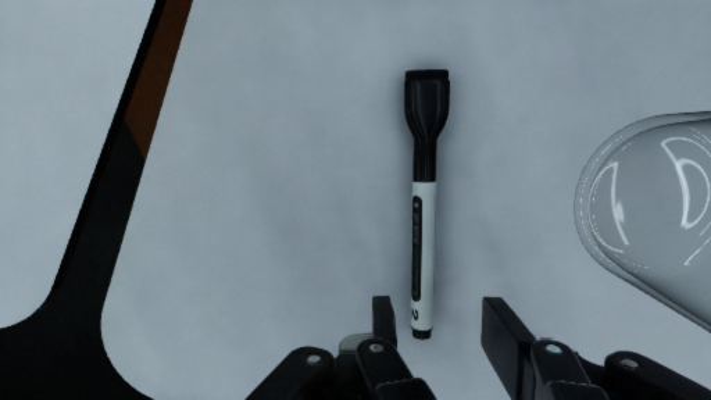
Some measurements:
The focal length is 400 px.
the spot at pixel <27, 145> sideways correction = Left: 182 mm.
shift to point the fingers at the spot at pixel <231, 342> = Left: 95 mm and down: 27 mm.
gripper-frame up/down to the spot at pixel <297, 90> = Up: 94 mm.
the spot at pixel <297, 90> side-to-side offset from the fingertips = Left: 59 mm.
forward distance from the jaw tips along the tool axis to the spot at pixel <297, 90> = 28 mm.
the spot at pixel <231, 342> distance along gripper axis = 27 mm.
up/down move to align with the spot at pixel <27, 145> (tool frame) = Up: 70 mm.
